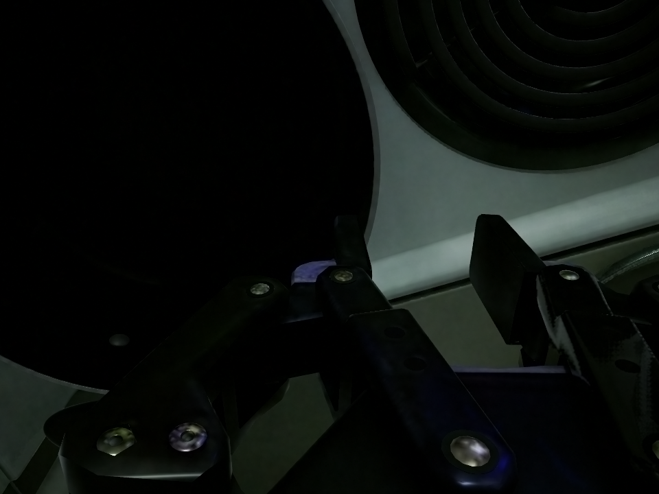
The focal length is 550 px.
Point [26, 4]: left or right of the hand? left
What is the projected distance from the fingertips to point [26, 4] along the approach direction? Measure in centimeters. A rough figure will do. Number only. 17
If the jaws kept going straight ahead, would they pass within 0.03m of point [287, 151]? no
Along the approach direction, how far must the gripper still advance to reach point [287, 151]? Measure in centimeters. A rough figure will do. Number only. 16
